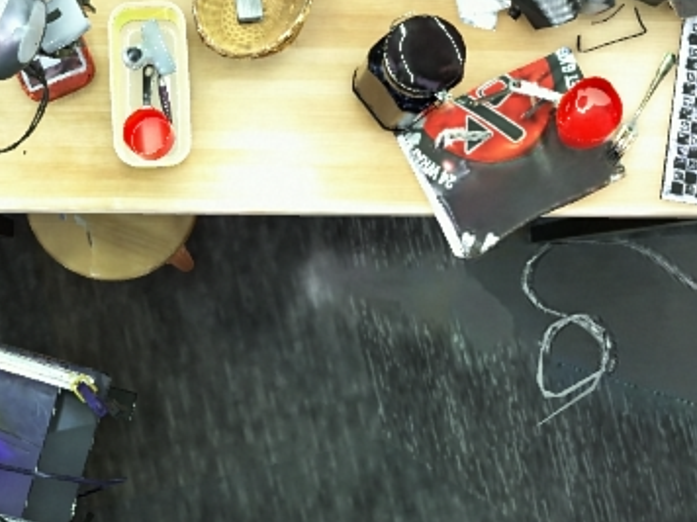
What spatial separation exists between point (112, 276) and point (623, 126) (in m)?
0.920

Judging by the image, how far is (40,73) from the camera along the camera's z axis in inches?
39.68

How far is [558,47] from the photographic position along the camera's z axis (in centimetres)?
136.2

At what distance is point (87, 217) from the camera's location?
60.49 inches

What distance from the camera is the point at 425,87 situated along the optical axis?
1.140m

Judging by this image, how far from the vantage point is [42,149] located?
122.3 cm

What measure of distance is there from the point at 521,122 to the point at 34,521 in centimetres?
100.4

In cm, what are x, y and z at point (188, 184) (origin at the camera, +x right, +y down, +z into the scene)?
(-24.6, -11.8, 125.9)

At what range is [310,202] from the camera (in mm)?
1289

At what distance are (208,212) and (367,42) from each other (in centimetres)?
36.3

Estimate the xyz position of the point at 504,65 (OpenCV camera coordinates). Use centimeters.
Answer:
(23.9, -30.8, 134.7)

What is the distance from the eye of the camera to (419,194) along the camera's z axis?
1318 mm

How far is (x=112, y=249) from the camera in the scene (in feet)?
5.066

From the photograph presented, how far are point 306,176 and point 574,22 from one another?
19.35 inches

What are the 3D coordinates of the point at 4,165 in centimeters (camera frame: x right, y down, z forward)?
(-52.2, -14.7, 121.3)

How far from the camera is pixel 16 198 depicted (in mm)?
1215
